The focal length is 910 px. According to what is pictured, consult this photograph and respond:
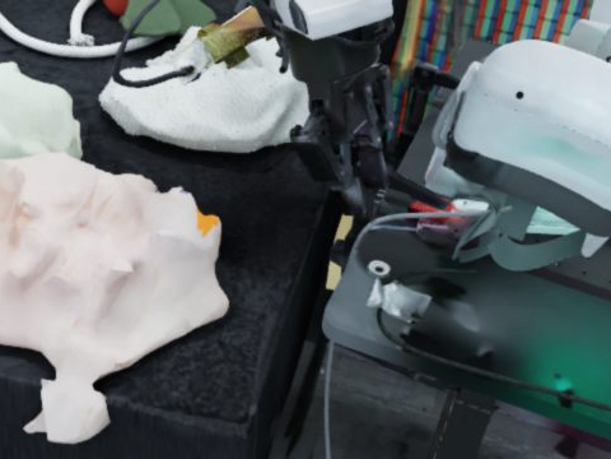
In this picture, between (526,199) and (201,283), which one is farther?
(526,199)

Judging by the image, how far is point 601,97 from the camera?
68.5cm

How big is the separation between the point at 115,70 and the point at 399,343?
1.063ft

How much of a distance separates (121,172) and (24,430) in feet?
0.92

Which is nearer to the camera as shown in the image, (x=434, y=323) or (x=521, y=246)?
(x=434, y=323)

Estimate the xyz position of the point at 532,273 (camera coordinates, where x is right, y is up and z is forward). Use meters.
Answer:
(0.215, -0.042, 0.863)

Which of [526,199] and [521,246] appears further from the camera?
[521,246]

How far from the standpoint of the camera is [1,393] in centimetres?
66.2

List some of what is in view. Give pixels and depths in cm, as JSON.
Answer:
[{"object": "white rope", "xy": [73, 51], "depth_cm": 99.6}, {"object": "headset", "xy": [586, 124], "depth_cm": 67.4}]

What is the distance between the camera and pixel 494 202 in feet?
2.64

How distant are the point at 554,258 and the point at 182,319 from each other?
0.34 m

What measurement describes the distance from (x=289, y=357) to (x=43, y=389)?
0.23m

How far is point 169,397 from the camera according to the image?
652 mm

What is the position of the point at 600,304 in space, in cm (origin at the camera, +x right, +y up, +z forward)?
(27.2, -6.9, 84.3)

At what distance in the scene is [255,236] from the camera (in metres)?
0.80

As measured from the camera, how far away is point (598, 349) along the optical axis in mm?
797

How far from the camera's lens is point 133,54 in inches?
40.21

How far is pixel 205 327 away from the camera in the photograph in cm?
70.9
